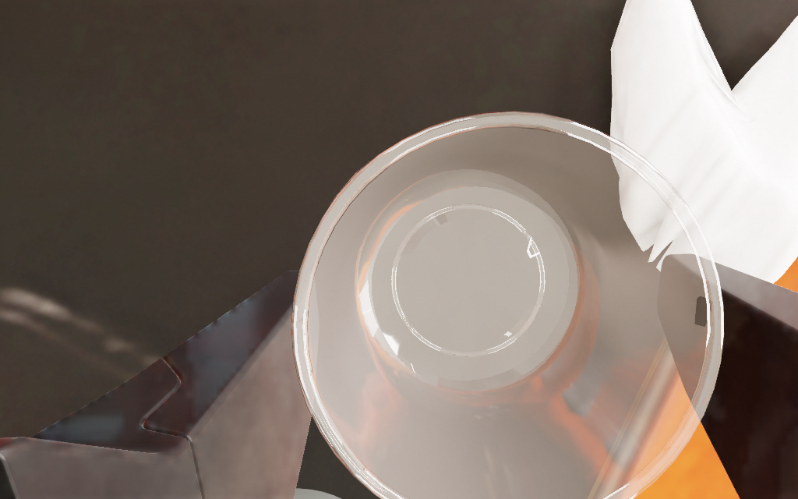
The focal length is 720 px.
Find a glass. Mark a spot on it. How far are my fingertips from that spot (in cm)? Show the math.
Where the fingertips would meet: pixel (474, 294), depth ≈ 11.4 cm
Glass: pixel (485, 325), depth ≈ 13.7 cm
Ahead = object depth − fingertip depth = 13.7 − 11.4 = 2.3 cm
Right of the fingertips ≈ 0.4 cm
Down from the fingertips ≈ 0.7 cm
Total distance = √(ahead² + right² + down²) = √(2.3² + 0.4² + 0.7²) = 2.4 cm
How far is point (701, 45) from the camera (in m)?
0.155
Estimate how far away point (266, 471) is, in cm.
8.3
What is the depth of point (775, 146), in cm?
15.5
